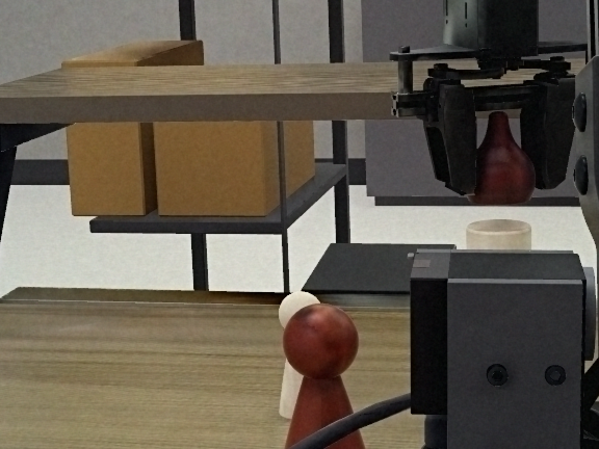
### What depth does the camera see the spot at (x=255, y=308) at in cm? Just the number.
89.8

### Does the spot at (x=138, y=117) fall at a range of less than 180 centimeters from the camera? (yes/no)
Yes

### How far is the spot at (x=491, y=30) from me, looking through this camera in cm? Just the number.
63.9

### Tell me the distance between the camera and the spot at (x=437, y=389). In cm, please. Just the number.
31.5

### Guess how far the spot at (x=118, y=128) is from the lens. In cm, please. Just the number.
223.8

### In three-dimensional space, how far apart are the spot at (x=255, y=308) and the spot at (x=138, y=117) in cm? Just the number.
13.6

